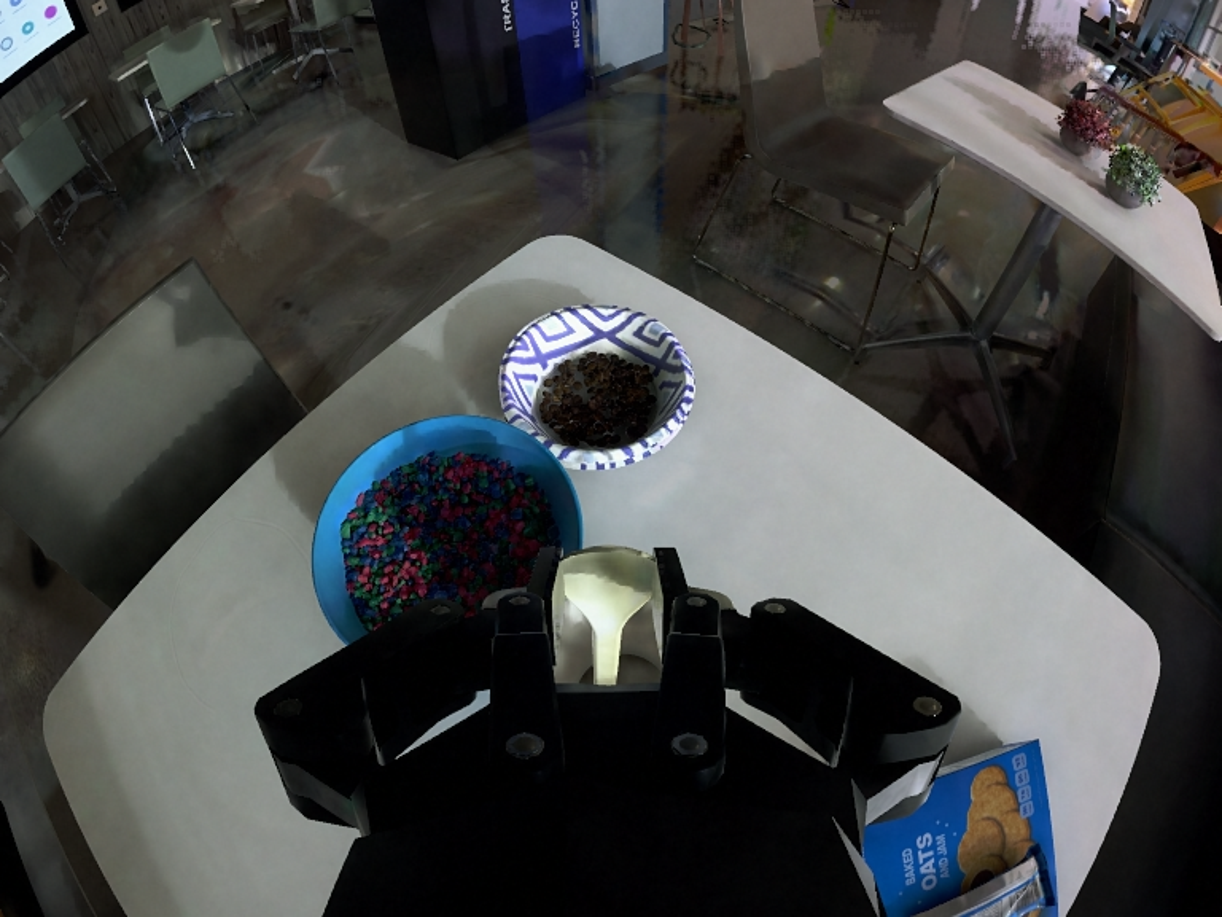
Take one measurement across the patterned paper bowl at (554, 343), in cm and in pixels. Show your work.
Real size ≈ 14.4 cm
Edge pixels: (499, 384), (693, 384)
Apparent size = 693 - 499 = 194 px
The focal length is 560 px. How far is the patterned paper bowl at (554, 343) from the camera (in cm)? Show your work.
Distance = focal length * real size / apparent size = 560 * 14.4 / 194 = 41.6 cm
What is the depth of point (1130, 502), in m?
0.67
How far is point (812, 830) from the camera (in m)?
0.05
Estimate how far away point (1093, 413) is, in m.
1.01
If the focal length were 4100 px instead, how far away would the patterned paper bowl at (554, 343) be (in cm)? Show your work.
Distance = focal length * real size / apparent size = 4100 * 14.4 / 194 = 304.3 cm
